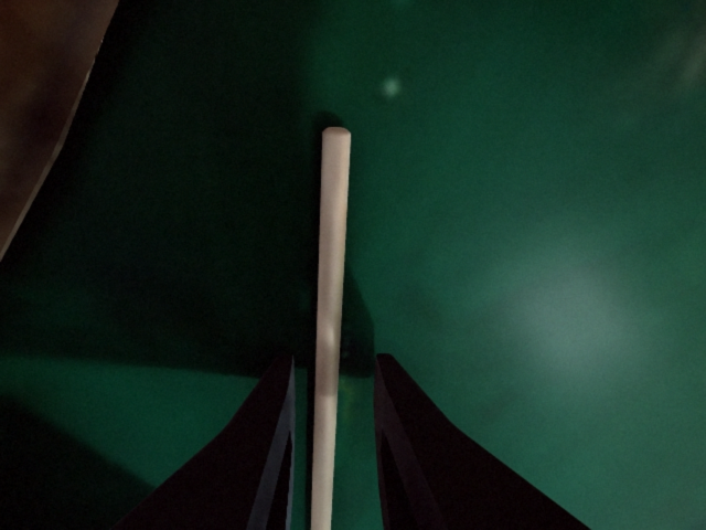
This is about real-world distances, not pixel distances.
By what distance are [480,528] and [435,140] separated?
66 mm

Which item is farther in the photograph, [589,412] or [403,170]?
[589,412]

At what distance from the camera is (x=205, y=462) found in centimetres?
7.1

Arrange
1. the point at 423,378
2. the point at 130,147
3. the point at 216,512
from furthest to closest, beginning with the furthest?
the point at 423,378 → the point at 130,147 → the point at 216,512

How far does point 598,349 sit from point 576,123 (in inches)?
2.01

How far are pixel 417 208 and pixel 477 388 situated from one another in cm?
4.6

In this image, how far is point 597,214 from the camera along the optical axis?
0.11 m

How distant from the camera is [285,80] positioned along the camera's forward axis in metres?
0.10

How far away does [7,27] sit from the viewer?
6.7 cm

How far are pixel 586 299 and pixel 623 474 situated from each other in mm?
54

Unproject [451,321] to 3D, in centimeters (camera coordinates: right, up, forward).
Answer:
(2.1, -1.2, 11.9)

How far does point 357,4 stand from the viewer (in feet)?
0.30

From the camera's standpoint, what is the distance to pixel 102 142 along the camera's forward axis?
9.9cm

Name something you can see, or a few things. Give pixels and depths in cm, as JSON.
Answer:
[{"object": "long wooden stick", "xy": [328, 250], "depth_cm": 10.4}]

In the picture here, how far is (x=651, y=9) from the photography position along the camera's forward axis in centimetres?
9.4

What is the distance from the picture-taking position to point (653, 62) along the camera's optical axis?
98 mm

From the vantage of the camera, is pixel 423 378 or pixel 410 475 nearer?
pixel 410 475

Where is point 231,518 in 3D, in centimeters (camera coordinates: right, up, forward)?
(-1.3, -2.7, 5.9)
